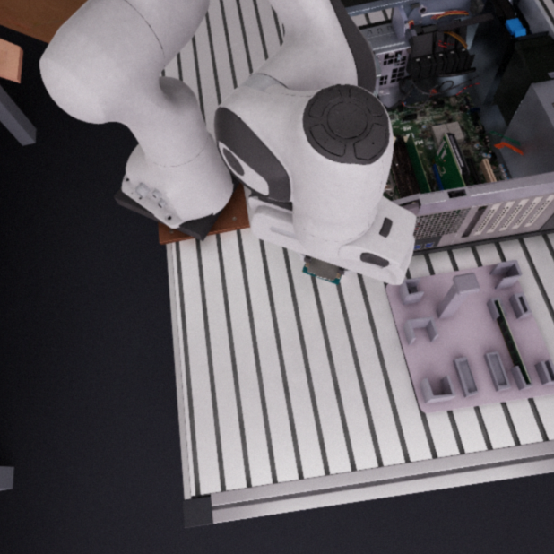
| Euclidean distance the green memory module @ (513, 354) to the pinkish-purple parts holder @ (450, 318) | 10 centimetres |
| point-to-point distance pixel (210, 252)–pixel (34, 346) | 117 centimetres |
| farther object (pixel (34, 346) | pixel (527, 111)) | Pixel (34, 346) |
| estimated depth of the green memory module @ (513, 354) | 71 centimetres |
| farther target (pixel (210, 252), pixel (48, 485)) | Pixel (48, 485) |
